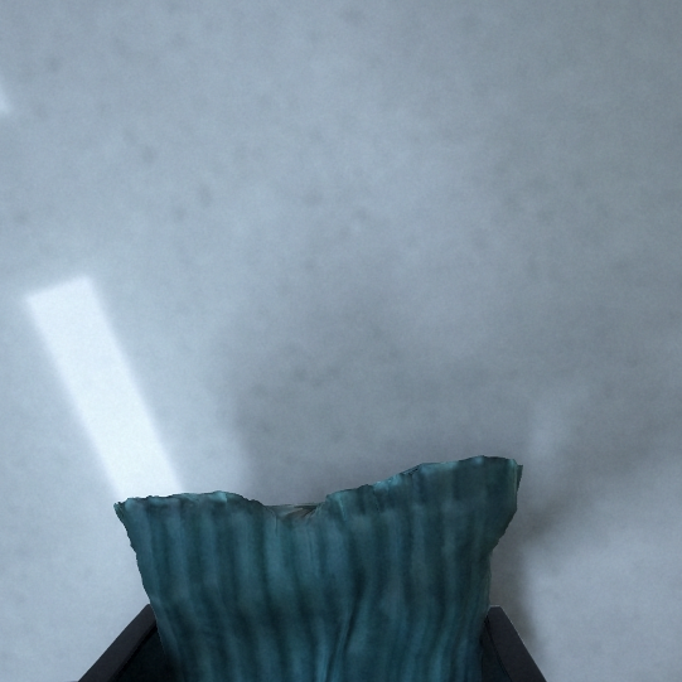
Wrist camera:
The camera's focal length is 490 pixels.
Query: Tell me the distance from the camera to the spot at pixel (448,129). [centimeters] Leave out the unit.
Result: 12.6
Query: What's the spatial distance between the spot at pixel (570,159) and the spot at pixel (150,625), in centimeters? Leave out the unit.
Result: 15.1
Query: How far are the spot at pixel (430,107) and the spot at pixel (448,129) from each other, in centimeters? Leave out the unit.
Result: 0.7
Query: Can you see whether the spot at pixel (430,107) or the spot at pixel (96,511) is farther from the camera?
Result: spot at pixel (96,511)
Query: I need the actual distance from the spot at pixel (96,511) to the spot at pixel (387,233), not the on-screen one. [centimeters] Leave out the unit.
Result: 12.0
